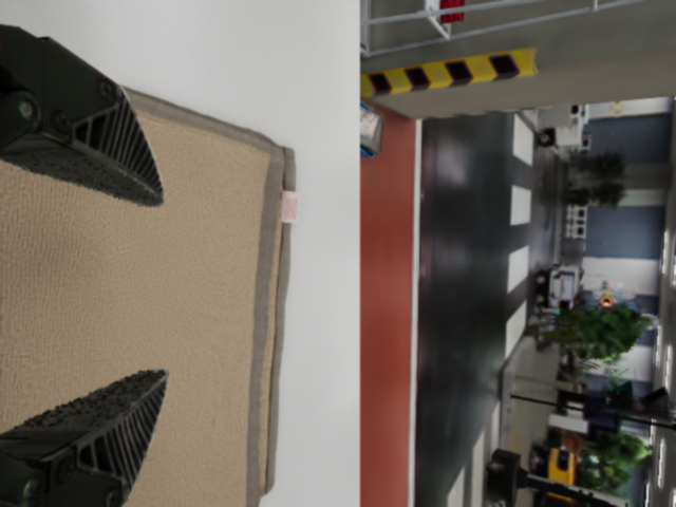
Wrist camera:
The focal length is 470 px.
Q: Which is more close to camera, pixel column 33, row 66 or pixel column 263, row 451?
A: pixel column 33, row 66
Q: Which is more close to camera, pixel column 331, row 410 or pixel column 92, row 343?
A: pixel column 92, row 343
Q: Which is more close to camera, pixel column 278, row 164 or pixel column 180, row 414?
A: pixel column 180, row 414
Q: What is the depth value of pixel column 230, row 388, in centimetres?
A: 38.3
